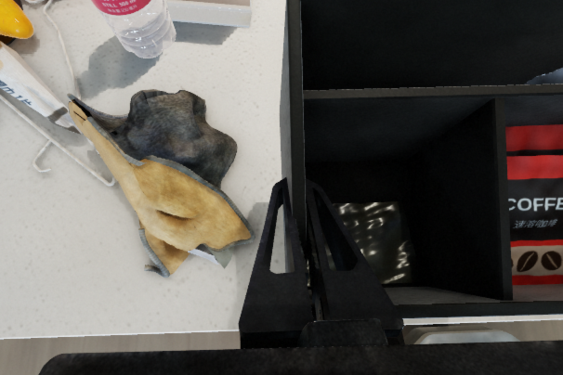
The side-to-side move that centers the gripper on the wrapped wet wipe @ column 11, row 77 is 26 cm left.
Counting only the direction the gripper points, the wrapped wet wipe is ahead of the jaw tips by 19 cm.
